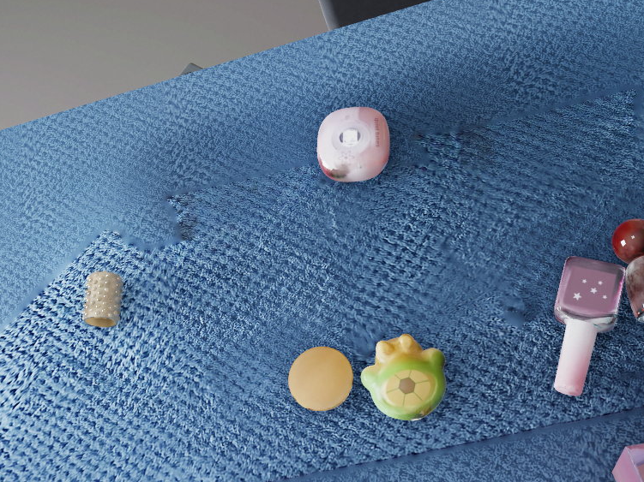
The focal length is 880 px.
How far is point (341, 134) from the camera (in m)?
0.592
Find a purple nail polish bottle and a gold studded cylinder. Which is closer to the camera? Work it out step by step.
Purple nail polish bottle: pixel (597, 290), depth ≈ 50.6 cm
Gold studded cylinder: pixel (106, 290), depth ≈ 59.6 cm
Depths: 50.6 < 59.6
Closer: purple nail polish bottle
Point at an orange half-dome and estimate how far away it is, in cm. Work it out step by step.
Position in the image: (322, 375)
Edges: (288, 378), (353, 378)
Size in the image = 353 − 288 = 65 px
Real size ≈ 4.0 cm
Distance from the camera = focal length × real size / size in the image = 880 × 4.0 / 65 = 54.2 cm
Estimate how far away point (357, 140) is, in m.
0.586
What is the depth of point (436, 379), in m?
0.508
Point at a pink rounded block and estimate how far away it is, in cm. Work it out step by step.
Position in the image: (341, 141)
Edges: (317, 144), (390, 144)
Size in the image = 390 − 317 = 73 px
Real size ≈ 4.9 cm
Distance from the camera = focal length × real size / size in the image = 880 × 4.9 / 73 = 59.1 cm
